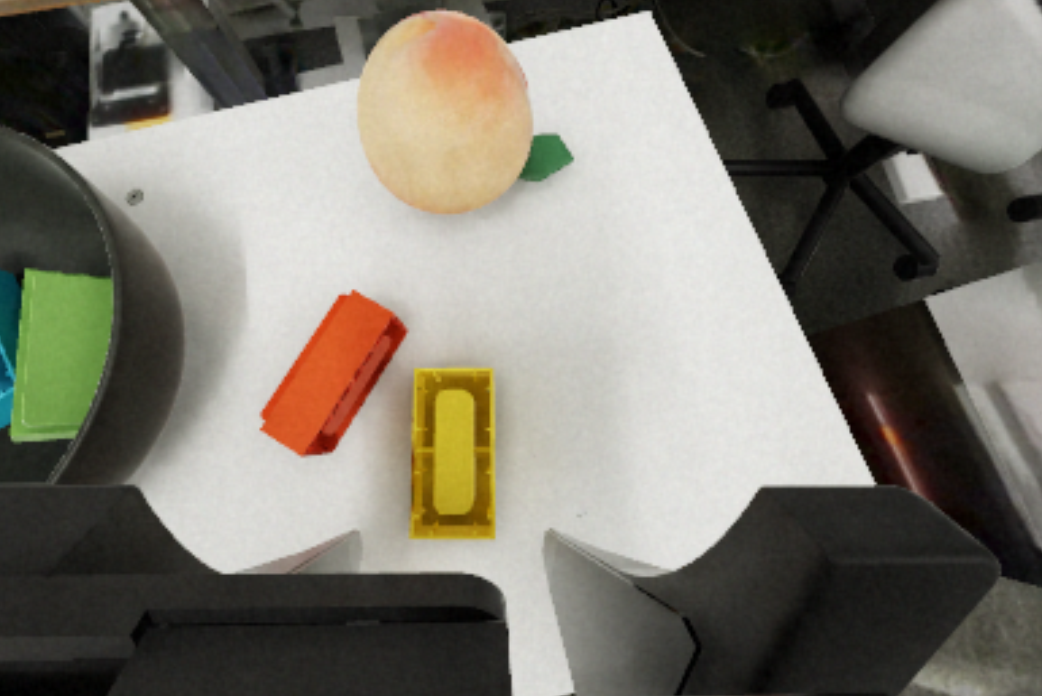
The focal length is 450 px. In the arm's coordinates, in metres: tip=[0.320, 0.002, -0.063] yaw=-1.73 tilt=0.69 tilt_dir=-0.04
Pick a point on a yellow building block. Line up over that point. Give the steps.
Yellow building block: pixel (461, 459)
Spot straight below the gripper: (460, 523)
Offset right in the picture ≈ 0.001 m
Offset up in the picture ≈ 0.026 m
Picture right, in the arm's axes = (cos(yaw), sin(yaw)) = (cos(-1.73), sin(-1.73)) = (-0.159, -0.987)
Picture up, in the arm's axes = (-sin(yaw), cos(yaw)) = (0.987, -0.159)
Move = offset right * picture right + offset up * picture up = 0.001 * (-0.159, -0.987) + 0.026 * (0.987, -0.159) = (0.026, -0.005) m
New position = tip + move = (0.320, 0.002) + (0.026, -0.005) = (0.346, -0.003) m
Length of the move = sqrt(0.026^2 + (-0.005)^2) = 0.026 m
Lined up before moving (within 0.02 m)? 0.026 >= 0.02, so no
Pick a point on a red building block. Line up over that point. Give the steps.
Red building block: pixel (353, 337)
Spot straight below the gripper: (460, 523)
Offset right in the picture ≈ -0.041 m
Offset up in the picture ≈ 0.071 m
Picture right, in the arm's axes = (cos(yaw), sin(yaw)) = (cos(-1.73), sin(-1.73)) = (-0.159, -0.987)
Picture up, in the arm's axes = (-sin(yaw), cos(yaw)) = (0.987, -0.159)
Move = offset right * picture right + offset up * picture up = -0.041 * (-0.159, -0.987) + 0.071 * (0.987, -0.159) = (0.077, 0.029) m
New position = tip + move = (0.320, 0.002) + (0.077, 0.029) = (0.397, 0.031) m
Length of the move = sqrt(0.077^2 + 0.029^2) = 0.082 m
Lined up before moving (within 0.02 m)? 0.082 >= 0.02, so no
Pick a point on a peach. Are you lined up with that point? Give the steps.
Peach: pixel (439, 77)
Spot straight below the gripper: (460, 523)
Offset right in the picture ≈ -0.005 m
Offset up in the picture ≈ 0.151 m
Picture right, in the arm's axes = (cos(yaw), sin(yaw)) = (cos(-1.73), sin(-1.73)) = (-0.159, -0.987)
Picture up, in the arm's axes = (-sin(yaw), cos(yaw)) = (0.987, -0.159)
Move = offset right * picture right + offset up * picture up = -0.005 * (-0.159, -0.987) + 0.151 * (0.987, -0.159) = (0.150, -0.019) m
New position = tip + move = (0.320, 0.002) + (0.150, -0.019) = (0.470, -0.017) m
Length of the move = sqrt(0.150^2 + (-0.019)^2) = 0.151 m
Lined up (within 0.02 m)? 0.151 >= 0.02, so no
